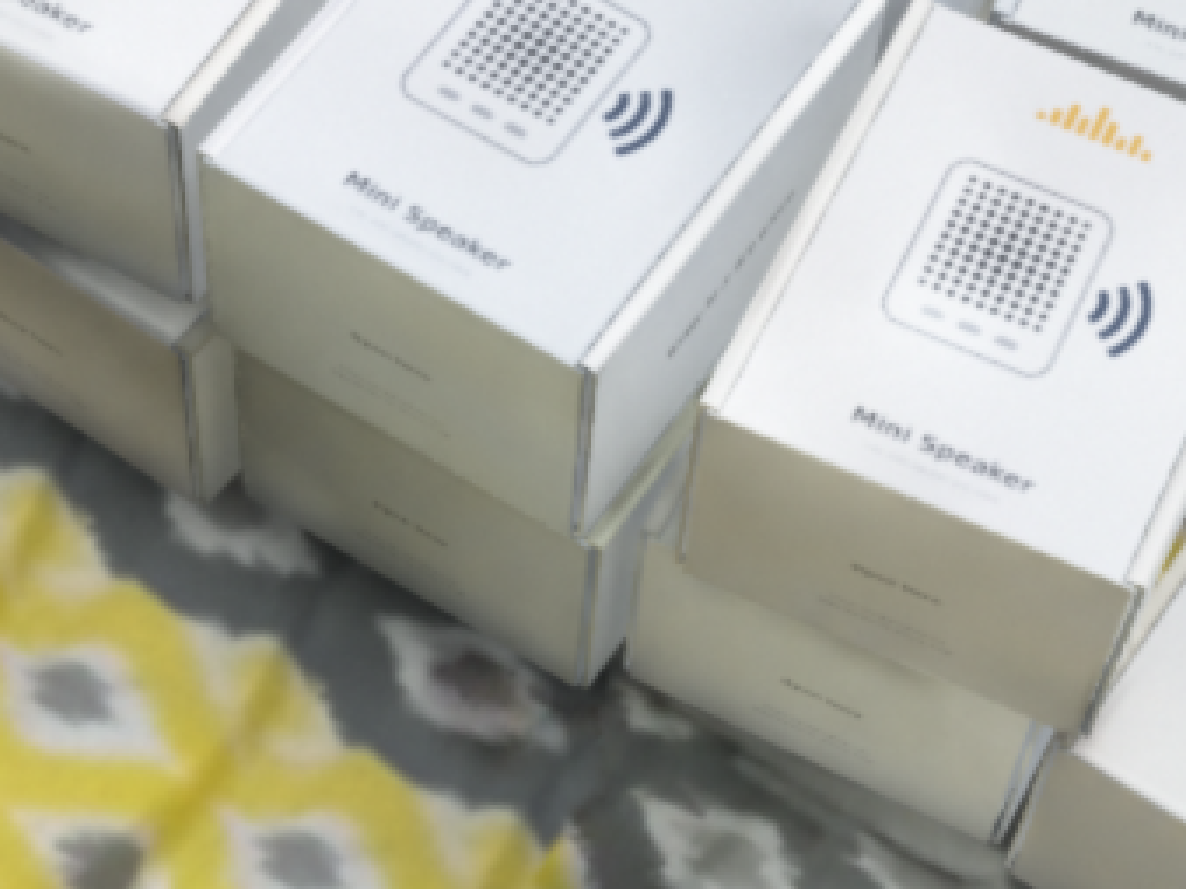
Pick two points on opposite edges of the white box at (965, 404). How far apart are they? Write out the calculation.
True size ≈ 17.9 cm
Opposite edges: (863, 647), (1105, 72)
Size in pixels = √((1105 - 863)² + (647 - 72)²) = 624 px
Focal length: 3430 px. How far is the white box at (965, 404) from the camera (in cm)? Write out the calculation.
Depth = focal length · true size / size in pixels = 3430 · 17.9 / 624 = 98.4 cm
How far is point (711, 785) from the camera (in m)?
1.059
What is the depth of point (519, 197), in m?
0.943
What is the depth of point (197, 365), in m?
1.017
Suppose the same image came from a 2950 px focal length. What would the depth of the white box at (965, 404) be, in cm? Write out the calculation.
Depth = focal length · true size / size in pixels = 2950 · 17.9 / 624 = 84.6 cm
